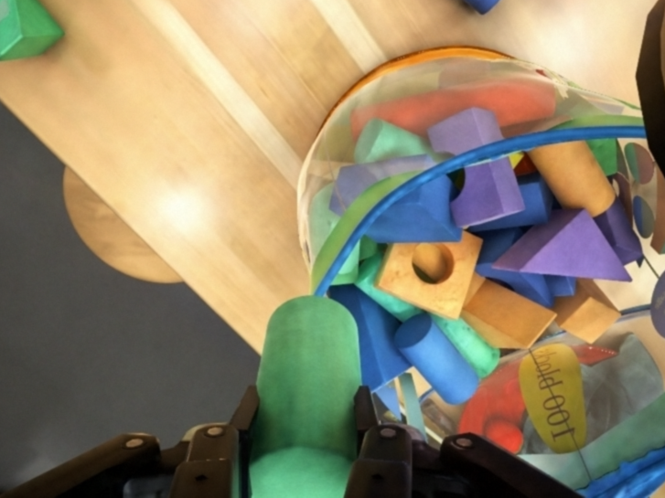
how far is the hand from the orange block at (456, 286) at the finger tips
It's 259 millimeters.

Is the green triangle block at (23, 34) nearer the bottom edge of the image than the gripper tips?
No.

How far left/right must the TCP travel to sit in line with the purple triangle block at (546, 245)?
For the purple triangle block at (546, 245): 166 millimeters to the right.

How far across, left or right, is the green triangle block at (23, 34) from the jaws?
Best guess: 253 millimeters to the left.

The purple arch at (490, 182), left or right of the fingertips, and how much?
Close to 114 millimeters to the right.

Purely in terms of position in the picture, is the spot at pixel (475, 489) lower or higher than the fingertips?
The spot at pixel (475, 489) is lower in the picture.

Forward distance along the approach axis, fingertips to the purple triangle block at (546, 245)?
191 millimeters in the pointing direction.

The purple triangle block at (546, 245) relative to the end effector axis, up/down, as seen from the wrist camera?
47 millimeters up relative to the gripper axis.

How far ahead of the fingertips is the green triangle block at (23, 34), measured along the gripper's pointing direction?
The green triangle block at (23, 34): 246 millimeters.

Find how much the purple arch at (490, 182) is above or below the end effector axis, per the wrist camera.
Jog 91 millimeters up.

